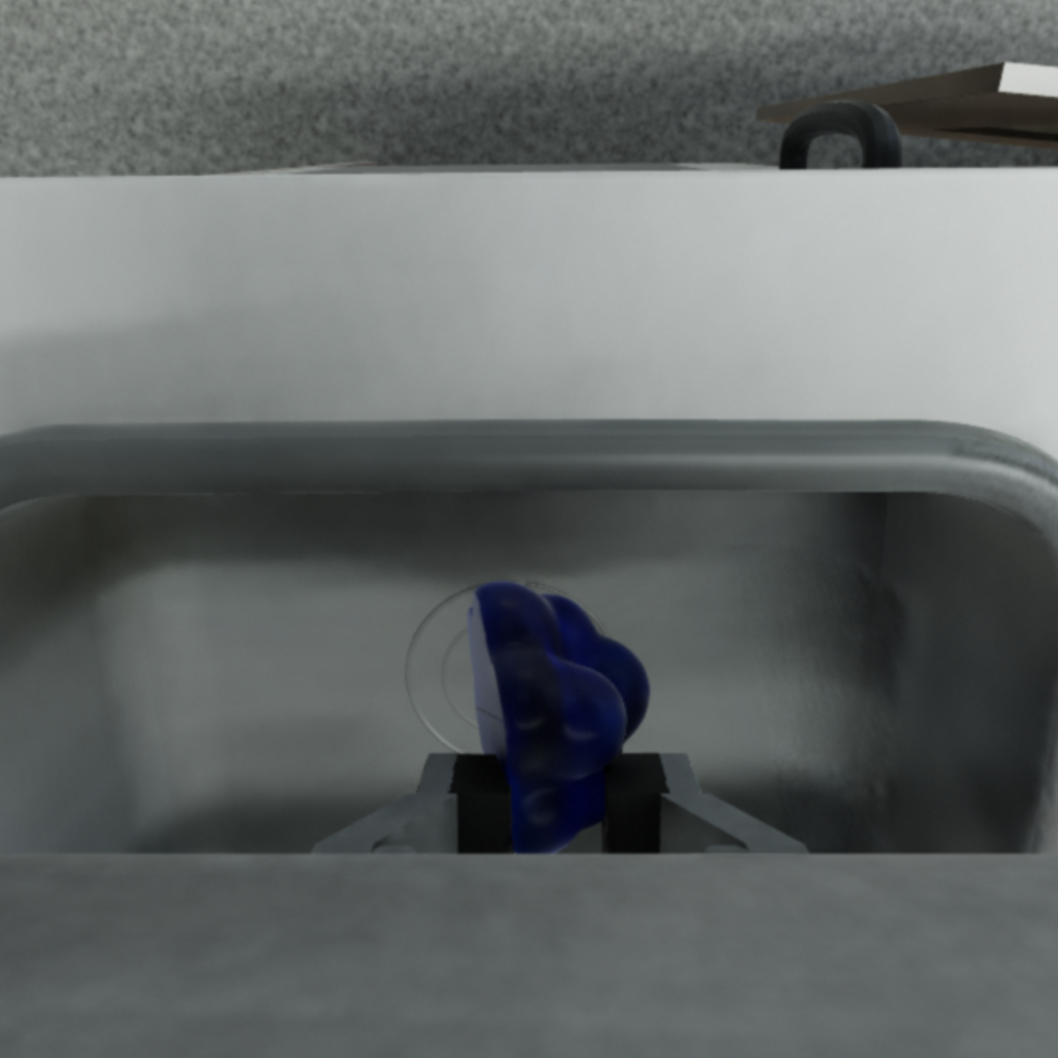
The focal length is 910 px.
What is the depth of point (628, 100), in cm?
78.9
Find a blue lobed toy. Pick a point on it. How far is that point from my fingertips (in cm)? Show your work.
Where the fingertips would meet: at (558, 789), depth: about 15.8 cm
Blue lobed toy: at (560, 731), depth: about 13.8 cm
Forward = object depth - fingertip depth = 13.8 - 15.8 = -2.0 cm
Right of the fingertips: about 0.0 cm
Down from the fingertips: about -1.7 cm
Distance = sqrt(forward^2 + right^2 + down^2) = sqrt((-2.0)^2 + 0.0^2 + (-1.7)^2) = 2.6 cm
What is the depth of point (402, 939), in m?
0.090
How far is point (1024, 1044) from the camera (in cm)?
7.7
